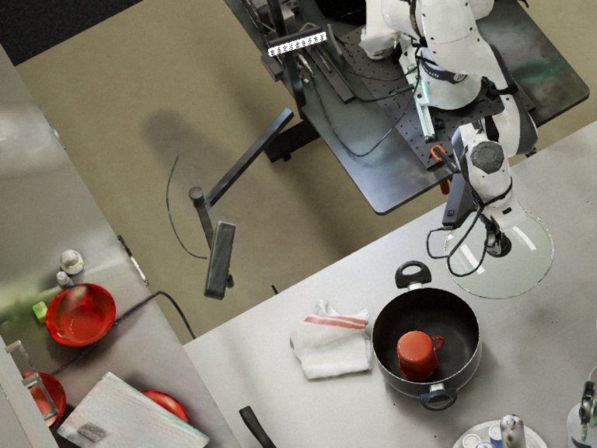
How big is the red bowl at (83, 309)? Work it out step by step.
True size ≈ 16.9 cm
Edges: (48, 331), (113, 298)
Size in the image = √((113 − 48)² + (331 − 298)²) = 73 px
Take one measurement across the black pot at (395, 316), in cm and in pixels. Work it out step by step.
True size ≈ 25.6 cm
Edges: (382, 308), (476, 370)
Size in the image = √((476 − 382)² + (370 − 308)²) = 113 px
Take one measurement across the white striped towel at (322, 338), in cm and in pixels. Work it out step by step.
True size ≈ 18.1 cm
Edges: (290, 340), (368, 336)
Size in the image = √((368 − 290)² + (340 − 336)²) = 78 px
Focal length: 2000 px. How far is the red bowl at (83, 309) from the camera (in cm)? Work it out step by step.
Distance = focal length × true size ÷ size in the image = 2000 × 16.9 ÷ 73 = 463.0 cm
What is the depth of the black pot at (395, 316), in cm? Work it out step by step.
Distance = focal length × true size ÷ size in the image = 2000 × 25.6 ÷ 113 = 453.1 cm
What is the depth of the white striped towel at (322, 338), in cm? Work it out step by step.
Distance = focal length × true size ÷ size in the image = 2000 × 18.1 ÷ 78 = 464.1 cm
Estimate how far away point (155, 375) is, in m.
4.62
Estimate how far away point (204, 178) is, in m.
6.00
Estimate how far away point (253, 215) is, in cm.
590.0
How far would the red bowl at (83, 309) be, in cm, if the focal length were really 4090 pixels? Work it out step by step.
Distance = focal length × true size ÷ size in the image = 4090 × 16.9 ÷ 73 = 946.9 cm
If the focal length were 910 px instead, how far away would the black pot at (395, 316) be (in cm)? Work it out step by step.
Distance = focal length × true size ÷ size in the image = 910 × 25.6 ÷ 113 = 206.2 cm
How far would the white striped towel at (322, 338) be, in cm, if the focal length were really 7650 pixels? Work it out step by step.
Distance = focal length × true size ÷ size in the image = 7650 × 18.1 ÷ 78 = 1775.2 cm
